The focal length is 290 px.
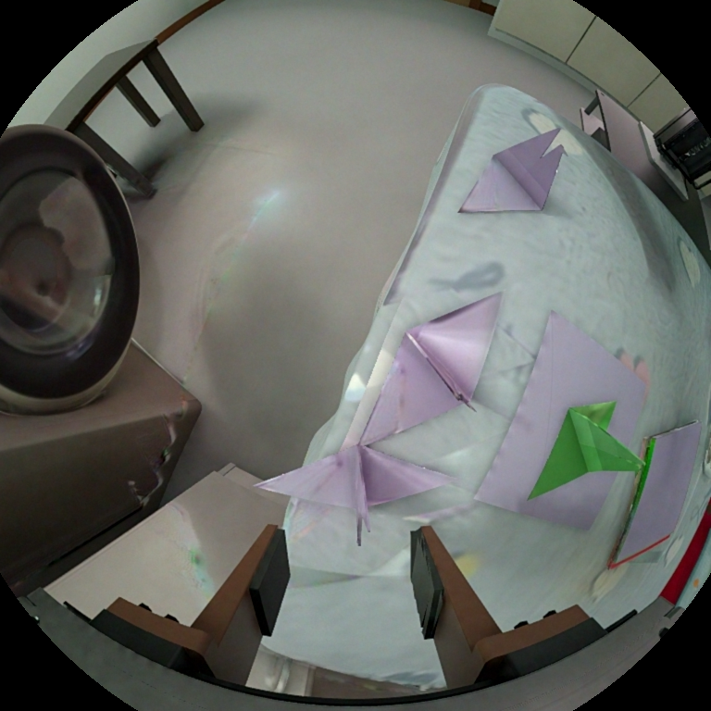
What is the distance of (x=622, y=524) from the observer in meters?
0.170

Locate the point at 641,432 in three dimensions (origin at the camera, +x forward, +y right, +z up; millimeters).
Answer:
(176, 282, -76)

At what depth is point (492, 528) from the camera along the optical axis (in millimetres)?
175

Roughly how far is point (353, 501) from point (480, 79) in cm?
145.2

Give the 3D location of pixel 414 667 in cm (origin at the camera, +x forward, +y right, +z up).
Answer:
(16.7, 6.2, -32.9)

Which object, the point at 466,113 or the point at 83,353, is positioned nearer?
the point at 466,113

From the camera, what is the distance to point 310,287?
2.229 feet

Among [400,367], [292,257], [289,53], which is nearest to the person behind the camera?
[400,367]

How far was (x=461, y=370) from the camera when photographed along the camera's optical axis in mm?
178

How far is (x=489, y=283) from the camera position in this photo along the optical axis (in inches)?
7.19

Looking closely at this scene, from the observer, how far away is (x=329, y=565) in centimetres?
17.5

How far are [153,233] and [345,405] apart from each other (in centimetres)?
91.3

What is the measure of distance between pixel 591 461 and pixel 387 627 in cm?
22.3

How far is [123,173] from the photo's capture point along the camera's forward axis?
54.9 centimetres

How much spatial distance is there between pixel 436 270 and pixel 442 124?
90.2 centimetres

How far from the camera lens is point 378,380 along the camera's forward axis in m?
0.181

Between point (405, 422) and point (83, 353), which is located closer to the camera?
point (405, 422)
